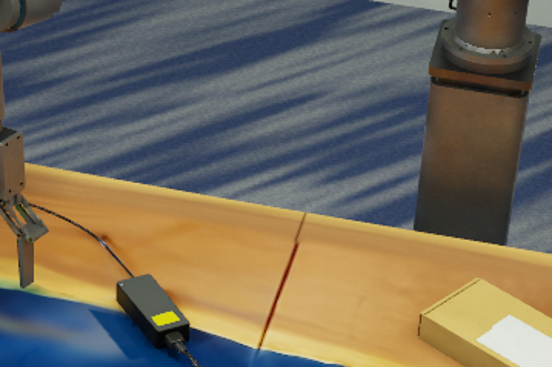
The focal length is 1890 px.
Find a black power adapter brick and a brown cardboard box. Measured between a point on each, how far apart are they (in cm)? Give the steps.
Black power adapter brick: at (169, 326), depth: about 244.4 cm
Brown cardboard box: at (523, 346), depth: about 244.6 cm
Offset across the image: about 45.9 cm
Depth offset = 244.6 - 244.4 = 0.2 cm
Distance = sqrt(offset across the image^2 + depth offset^2) = sqrt(45.9^2 + 0.2^2) = 45.9 cm
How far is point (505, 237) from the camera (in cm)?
283.6
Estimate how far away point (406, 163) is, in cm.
416.5
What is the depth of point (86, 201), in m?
2.718
